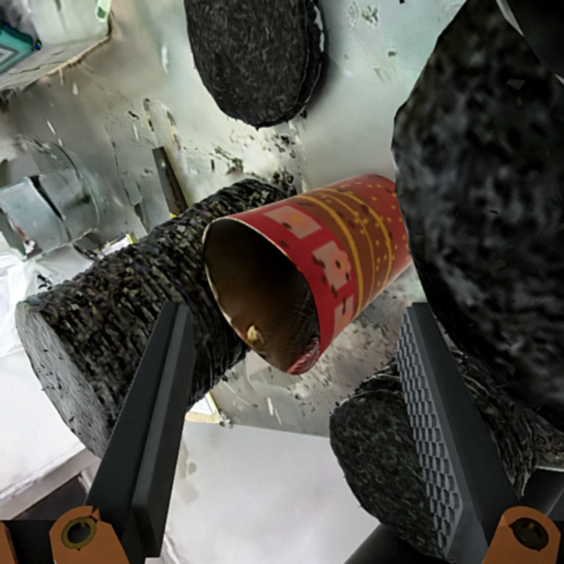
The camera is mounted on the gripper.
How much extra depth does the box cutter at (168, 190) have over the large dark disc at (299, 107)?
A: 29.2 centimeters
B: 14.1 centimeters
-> A
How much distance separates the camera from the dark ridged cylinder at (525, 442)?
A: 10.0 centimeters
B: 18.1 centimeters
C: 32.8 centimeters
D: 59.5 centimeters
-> D
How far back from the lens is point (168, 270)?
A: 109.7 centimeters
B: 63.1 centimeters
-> B
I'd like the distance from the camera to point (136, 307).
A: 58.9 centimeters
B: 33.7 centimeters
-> A
